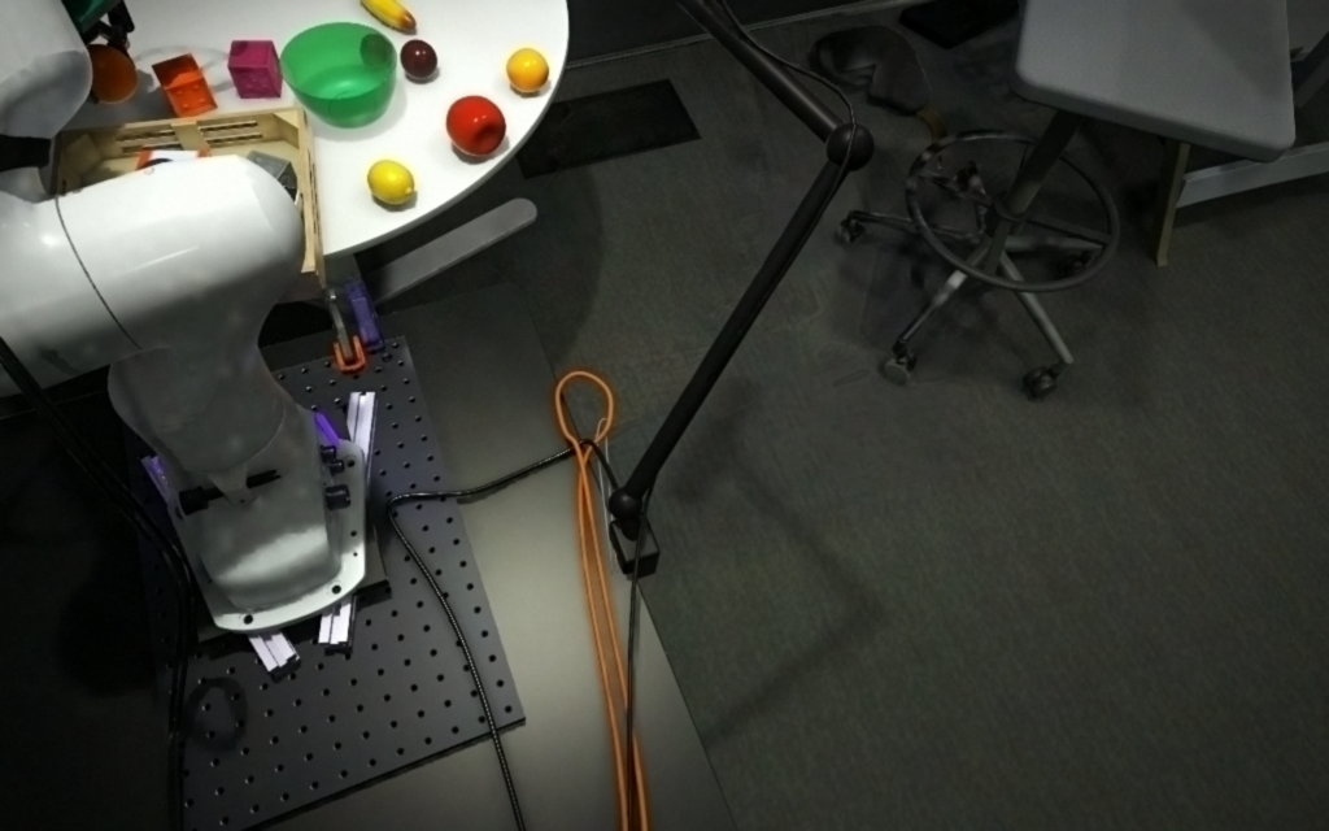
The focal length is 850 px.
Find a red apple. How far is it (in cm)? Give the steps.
Location: (473, 130)
Edges: (454, 145), (495, 104)
Apparent size = sqrt((495 - 454)^2 + (145 - 104)^2) = 58 px
True size ≈ 7.8 cm
Distance = focal length * true size / apparent size = 850 * 7.8 / 58 = 114.3 cm
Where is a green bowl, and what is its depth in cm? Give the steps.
Location: (343, 66)
Edges: (281, 75), (395, 75)
Apparent size = 395 - 281 = 114 px
True size ≈ 14.8 cm
Distance = focal length * true size / apparent size = 850 * 14.8 / 114 = 110.4 cm
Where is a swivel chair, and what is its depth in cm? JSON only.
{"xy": [1101, 53], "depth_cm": 141.8}
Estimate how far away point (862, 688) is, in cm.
161.5
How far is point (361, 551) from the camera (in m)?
0.825
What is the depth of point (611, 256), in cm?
207.2
